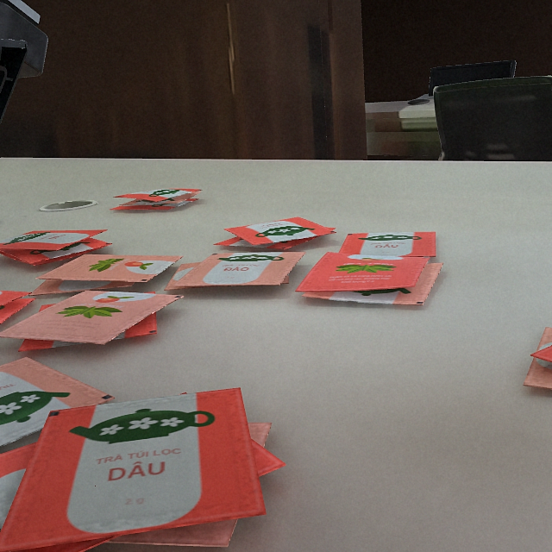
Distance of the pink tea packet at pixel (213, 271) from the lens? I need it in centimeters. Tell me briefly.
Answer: Close to 41.7 cm.
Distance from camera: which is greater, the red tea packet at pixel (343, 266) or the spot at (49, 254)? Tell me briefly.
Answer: That's the spot at (49, 254).
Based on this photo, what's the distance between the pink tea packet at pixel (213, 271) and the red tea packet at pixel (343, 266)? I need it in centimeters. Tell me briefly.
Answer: Somewhere around 7.9 cm.
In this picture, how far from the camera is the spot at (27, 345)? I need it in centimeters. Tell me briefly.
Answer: It's about 33.1 cm away.
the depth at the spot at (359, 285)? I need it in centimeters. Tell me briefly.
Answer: Looks like 37.0 cm.
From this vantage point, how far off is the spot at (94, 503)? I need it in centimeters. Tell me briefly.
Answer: Around 17.5 cm.
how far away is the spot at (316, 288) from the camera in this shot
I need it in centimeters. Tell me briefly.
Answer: The depth is 37.5 cm.
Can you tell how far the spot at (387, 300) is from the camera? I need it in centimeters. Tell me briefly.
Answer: Roughly 35.8 cm from the viewpoint.
